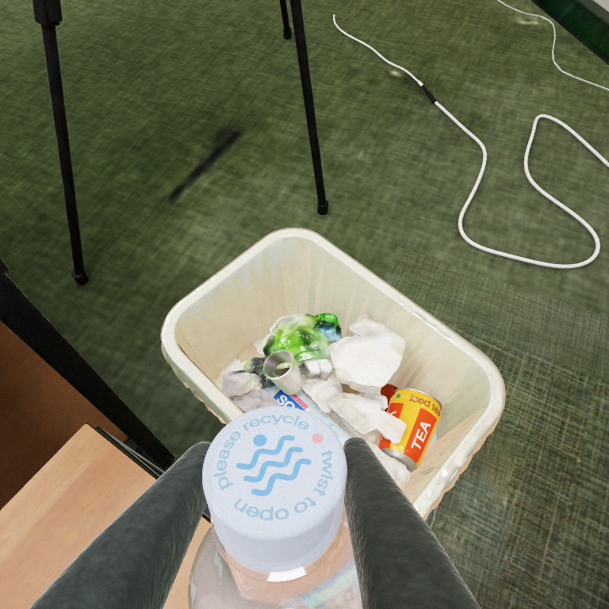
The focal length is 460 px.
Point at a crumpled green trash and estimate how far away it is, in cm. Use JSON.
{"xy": [287, 341], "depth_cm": 57.4}
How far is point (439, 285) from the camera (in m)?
0.976
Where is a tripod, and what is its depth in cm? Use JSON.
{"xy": [44, 9], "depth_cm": 64.1}
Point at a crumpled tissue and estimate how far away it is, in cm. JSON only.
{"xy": [327, 396], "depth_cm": 55.6}
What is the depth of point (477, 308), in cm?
94.6
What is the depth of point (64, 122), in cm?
75.4
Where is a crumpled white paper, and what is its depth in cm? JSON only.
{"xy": [353, 367], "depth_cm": 52.0}
